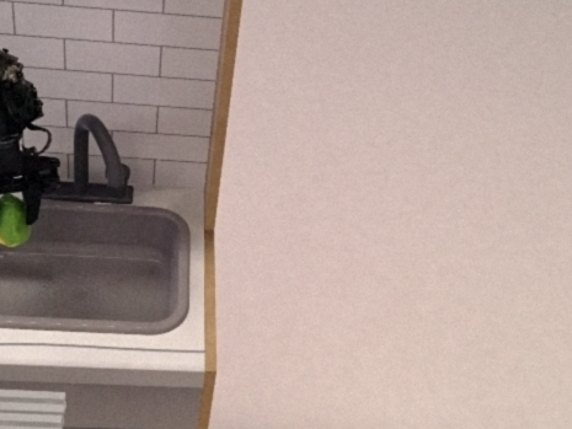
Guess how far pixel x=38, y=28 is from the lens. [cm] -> 83.4
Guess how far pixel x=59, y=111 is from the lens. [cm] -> 90.1
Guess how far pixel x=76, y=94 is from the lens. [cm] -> 88.9
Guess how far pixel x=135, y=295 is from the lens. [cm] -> 91.7
